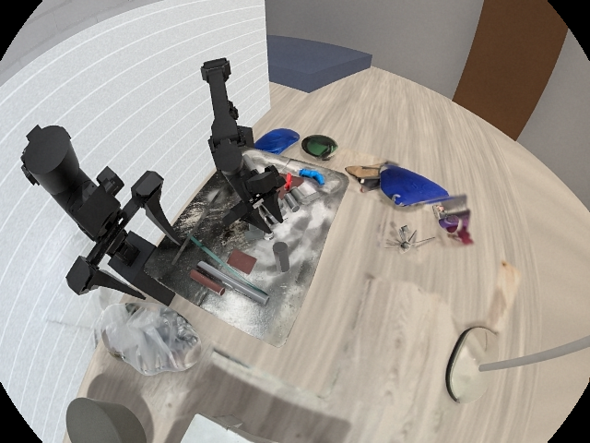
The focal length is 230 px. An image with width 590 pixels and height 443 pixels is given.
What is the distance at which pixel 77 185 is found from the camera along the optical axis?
19.2 cm

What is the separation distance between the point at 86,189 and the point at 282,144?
103.5 centimetres

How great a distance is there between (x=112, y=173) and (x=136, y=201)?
2.98 inches

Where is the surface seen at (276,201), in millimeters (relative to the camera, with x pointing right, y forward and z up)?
(-46, 560, 48)

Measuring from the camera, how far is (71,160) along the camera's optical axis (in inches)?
6.05

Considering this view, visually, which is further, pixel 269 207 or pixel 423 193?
pixel 423 193

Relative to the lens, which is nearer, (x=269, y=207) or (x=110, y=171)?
(x=110, y=171)

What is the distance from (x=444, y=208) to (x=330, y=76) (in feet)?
4.809

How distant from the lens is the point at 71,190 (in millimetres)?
185

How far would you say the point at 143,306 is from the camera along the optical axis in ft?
2.097

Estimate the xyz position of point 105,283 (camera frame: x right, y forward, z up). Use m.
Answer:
(-0.227, 0.204, -0.074)

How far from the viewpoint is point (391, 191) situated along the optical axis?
3.128ft

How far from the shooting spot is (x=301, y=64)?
1.668 metres

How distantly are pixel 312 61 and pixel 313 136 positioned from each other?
3.574 feet

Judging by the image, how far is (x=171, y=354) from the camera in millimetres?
556

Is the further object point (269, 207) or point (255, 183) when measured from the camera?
point (269, 207)

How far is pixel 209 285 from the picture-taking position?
519 millimetres
